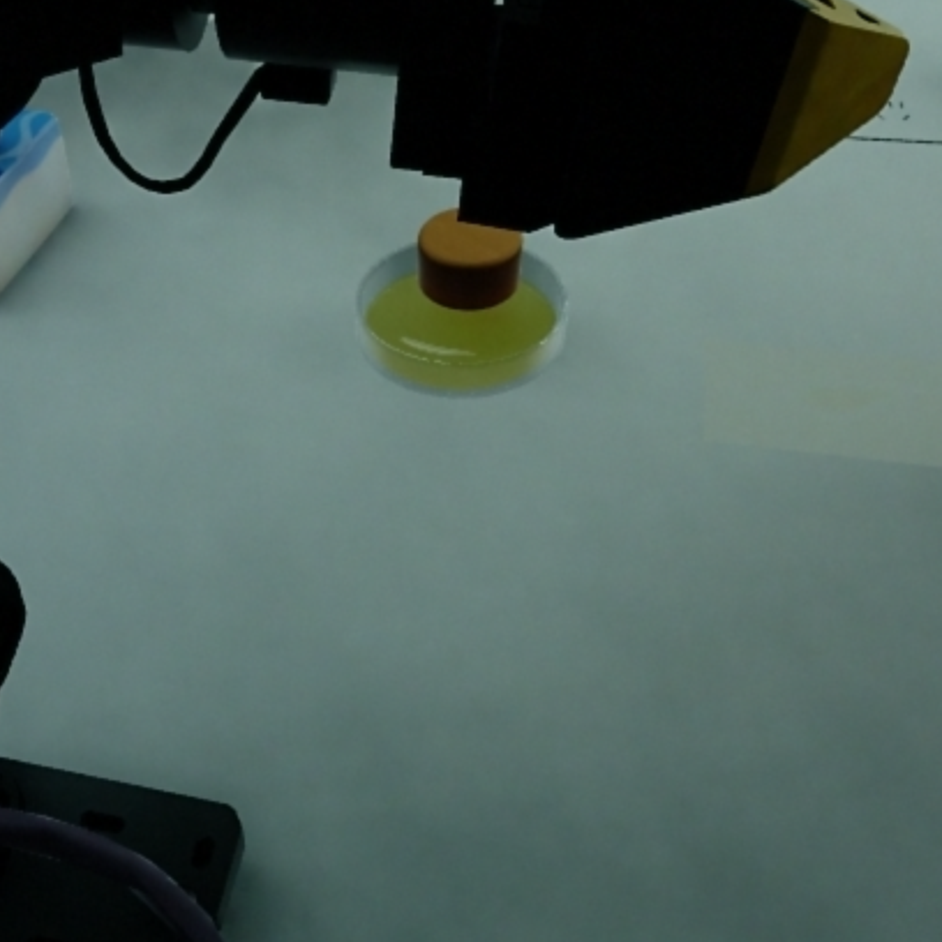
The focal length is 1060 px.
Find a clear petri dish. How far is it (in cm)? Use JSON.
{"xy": [398, 352], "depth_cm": 49.1}
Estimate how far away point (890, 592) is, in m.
0.408
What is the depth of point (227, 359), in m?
0.530
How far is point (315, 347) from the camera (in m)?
0.531
